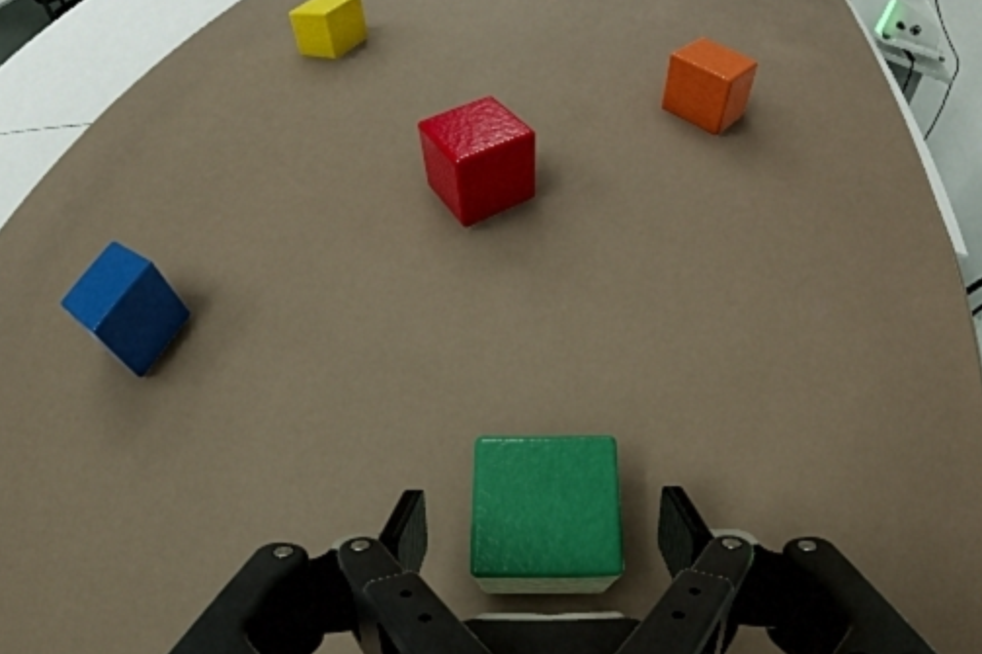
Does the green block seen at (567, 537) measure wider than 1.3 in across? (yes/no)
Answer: yes
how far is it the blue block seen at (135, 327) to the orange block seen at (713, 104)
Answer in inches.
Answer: 15.0
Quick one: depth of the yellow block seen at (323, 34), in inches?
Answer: 15.5
